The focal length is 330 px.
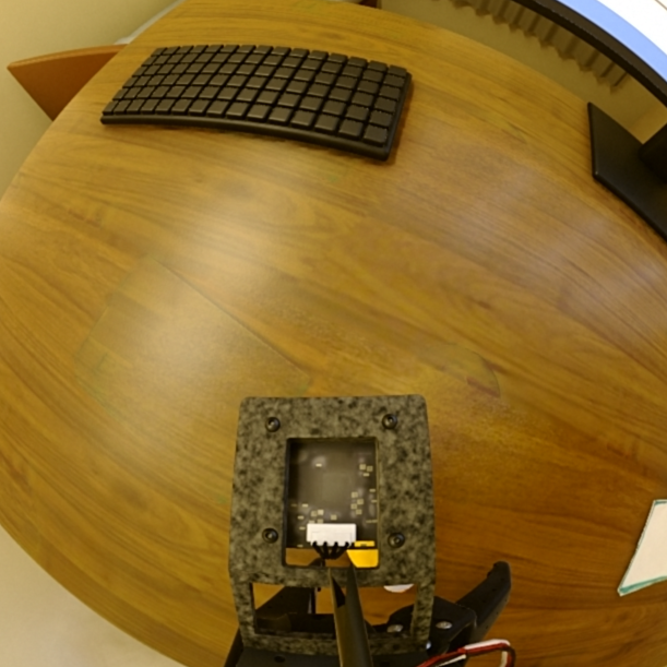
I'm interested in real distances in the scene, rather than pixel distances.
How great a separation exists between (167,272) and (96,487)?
0.557 ft

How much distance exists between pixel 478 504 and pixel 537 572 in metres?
0.098

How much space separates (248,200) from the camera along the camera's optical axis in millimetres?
219

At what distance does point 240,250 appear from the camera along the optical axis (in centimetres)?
21.2

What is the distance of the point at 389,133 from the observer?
0.218 meters

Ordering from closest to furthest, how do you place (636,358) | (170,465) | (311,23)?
(170,465), (636,358), (311,23)

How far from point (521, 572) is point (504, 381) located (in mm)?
156

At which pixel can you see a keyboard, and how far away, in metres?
(192, 75), 0.221 metres

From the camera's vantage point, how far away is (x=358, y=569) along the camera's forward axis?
59mm

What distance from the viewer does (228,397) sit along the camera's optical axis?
0.645 ft

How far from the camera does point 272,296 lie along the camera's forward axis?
20.8 centimetres

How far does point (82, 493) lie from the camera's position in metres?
0.180

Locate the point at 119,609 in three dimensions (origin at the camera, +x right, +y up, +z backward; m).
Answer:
(-0.175, -0.230, -0.163)

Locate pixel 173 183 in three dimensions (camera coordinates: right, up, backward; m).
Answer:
(-0.126, 0.118, -0.220)

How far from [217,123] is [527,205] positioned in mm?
263

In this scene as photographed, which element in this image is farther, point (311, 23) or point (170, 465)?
point (311, 23)

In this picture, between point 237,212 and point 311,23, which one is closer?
point 237,212

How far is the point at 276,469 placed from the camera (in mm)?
72
